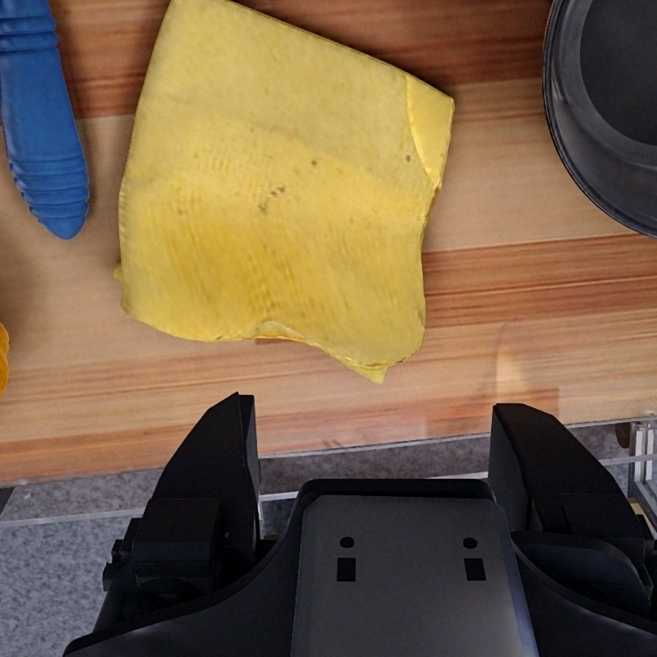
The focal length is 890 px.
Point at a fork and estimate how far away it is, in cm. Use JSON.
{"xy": [32, 100], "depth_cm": 28.7}
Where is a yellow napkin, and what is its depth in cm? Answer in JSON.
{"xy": [304, 217], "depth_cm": 31.5}
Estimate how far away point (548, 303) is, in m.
0.343
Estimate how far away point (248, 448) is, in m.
0.181
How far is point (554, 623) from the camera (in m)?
0.134
